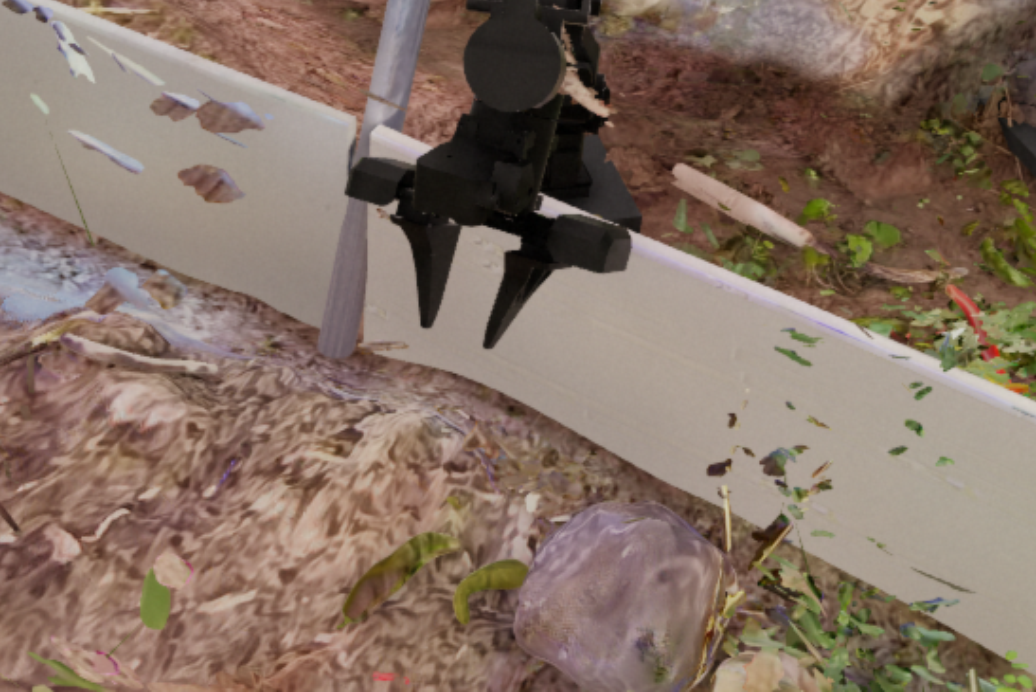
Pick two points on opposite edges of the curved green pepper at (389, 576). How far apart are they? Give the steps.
Real size ≈ 8.7 cm
Opposite edges: (343, 610), (447, 534)
Size in pixels = sqrt((447 - 343)^2 + (610 - 534)^2) = 129 px
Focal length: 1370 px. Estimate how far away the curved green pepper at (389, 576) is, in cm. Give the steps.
Distance = focal length * real size / size in pixels = 1370 * 8.7 / 129 = 92.4 cm
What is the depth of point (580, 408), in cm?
104.4
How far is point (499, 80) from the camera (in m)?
0.793
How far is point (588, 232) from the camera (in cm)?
85.3
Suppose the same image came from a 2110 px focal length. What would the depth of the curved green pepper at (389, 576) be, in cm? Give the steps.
Distance = focal length * real size / size in pixels = 2110 * 8.7 / 129 = 142.3 cm
